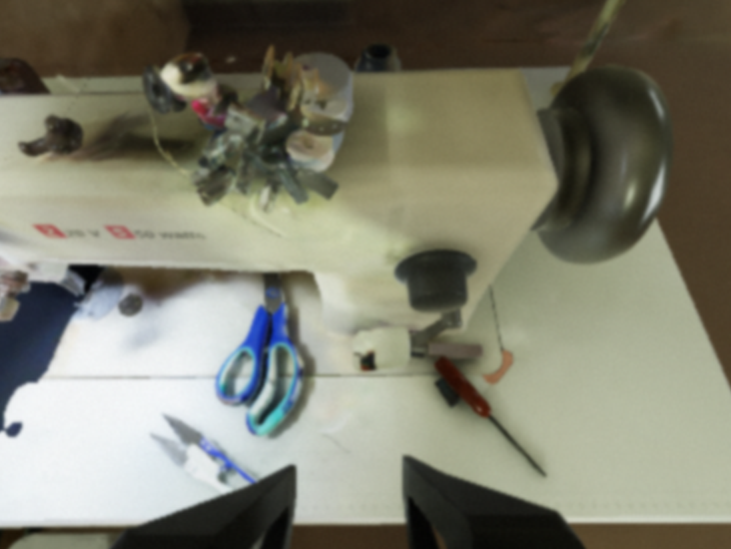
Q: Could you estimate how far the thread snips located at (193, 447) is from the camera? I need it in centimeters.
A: 32.8 centimetres
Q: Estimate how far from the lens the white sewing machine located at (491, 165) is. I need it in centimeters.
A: 18.5 centimetres
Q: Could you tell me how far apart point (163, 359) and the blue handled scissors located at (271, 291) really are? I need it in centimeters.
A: 12.2 centimetres
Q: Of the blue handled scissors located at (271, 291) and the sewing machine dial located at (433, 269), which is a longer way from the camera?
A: the blue handled scissors
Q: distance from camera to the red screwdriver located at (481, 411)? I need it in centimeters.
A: 33.6 centimetres
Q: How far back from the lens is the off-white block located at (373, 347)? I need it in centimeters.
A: 29.7 centimetres
